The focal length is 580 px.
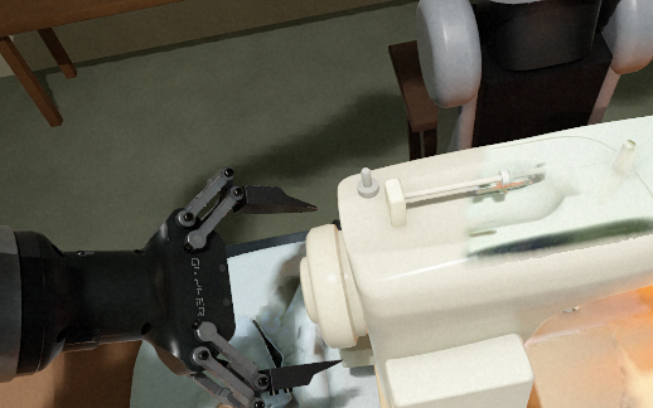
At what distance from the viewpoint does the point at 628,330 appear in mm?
485

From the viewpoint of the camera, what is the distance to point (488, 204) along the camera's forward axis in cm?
34.8

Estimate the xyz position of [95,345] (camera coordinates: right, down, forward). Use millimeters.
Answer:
(-116, 71, 293)

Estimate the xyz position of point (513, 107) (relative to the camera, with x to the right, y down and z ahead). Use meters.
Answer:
(0.237, -0.122, 0.734)

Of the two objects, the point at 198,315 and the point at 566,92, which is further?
the point at 566,92

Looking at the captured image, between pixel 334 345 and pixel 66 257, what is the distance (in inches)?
6.87

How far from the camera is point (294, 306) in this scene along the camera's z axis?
640 millimetres

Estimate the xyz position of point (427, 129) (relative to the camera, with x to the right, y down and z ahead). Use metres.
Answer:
(0.234, -0.172, 1.340)

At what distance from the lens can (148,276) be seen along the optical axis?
0.990 feet

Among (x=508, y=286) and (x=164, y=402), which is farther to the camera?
(x=164, y=402)

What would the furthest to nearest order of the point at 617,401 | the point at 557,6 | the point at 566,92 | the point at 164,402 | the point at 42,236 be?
the point at 566,92 → the point at 557,6 → the point at 164,402 → the point at 617,401 → the point at 42,236

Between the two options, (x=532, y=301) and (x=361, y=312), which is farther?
(x=361, y=312)

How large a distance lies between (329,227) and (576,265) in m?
0.156

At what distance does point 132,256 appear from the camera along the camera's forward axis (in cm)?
30.7

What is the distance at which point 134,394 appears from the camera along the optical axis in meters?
0.600

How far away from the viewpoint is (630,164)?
1.082ft

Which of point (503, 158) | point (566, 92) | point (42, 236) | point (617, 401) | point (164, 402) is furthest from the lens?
point (566, 92)

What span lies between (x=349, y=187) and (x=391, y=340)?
102mm

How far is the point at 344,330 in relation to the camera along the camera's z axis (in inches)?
14.42

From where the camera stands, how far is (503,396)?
38.1 cm

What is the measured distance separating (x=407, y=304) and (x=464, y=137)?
1.665 ft

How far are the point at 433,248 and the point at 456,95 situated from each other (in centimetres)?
41.6

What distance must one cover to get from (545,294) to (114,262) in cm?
23.5
